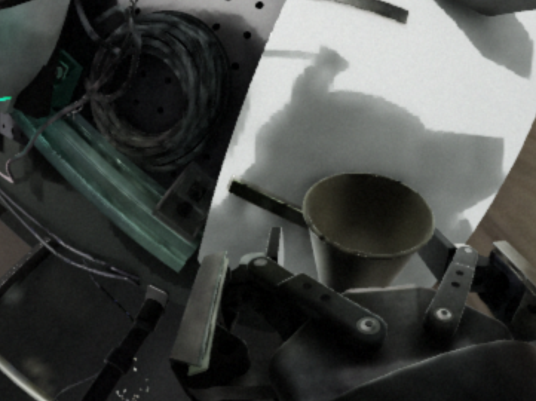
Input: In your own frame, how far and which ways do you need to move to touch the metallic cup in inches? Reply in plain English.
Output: 0.7 inches right, 0.5 inches down and 0.2 inches forward from the fingertips.
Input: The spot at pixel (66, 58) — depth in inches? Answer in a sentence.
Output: Its depth is about 6.2 inches.
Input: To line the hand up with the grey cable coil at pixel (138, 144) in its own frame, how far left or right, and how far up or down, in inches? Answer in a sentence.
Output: In the end effector's frame, pointing the fingers straight at the grey cable coil at pixel (138, 144) calls for a shift of 6.3 inches left and 2.2 inches up.
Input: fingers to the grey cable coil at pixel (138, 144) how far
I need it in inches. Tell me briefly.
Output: Something like 6.7 inches.
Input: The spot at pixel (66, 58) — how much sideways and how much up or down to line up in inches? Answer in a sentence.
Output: 9.9 inches left and 5.7 inches up should do it.
